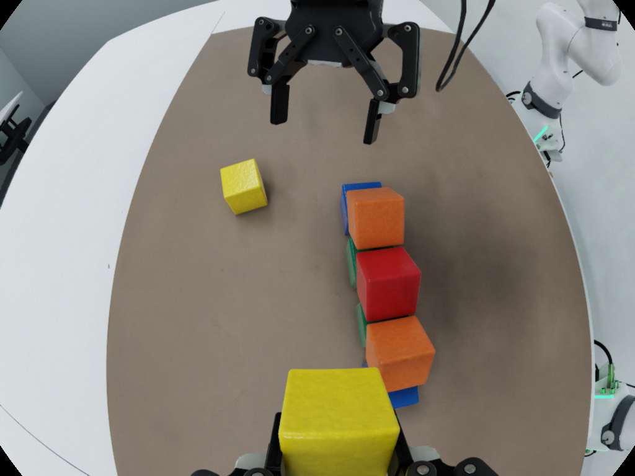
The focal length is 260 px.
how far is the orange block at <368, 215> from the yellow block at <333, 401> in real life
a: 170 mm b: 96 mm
a
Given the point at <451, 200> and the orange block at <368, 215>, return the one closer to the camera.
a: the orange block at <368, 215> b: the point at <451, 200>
a
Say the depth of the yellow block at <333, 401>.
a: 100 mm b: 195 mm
a
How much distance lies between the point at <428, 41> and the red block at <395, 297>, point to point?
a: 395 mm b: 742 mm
b
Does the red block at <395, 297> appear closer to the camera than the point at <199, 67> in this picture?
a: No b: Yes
b
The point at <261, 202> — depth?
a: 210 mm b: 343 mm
b
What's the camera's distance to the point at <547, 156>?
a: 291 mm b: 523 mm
b
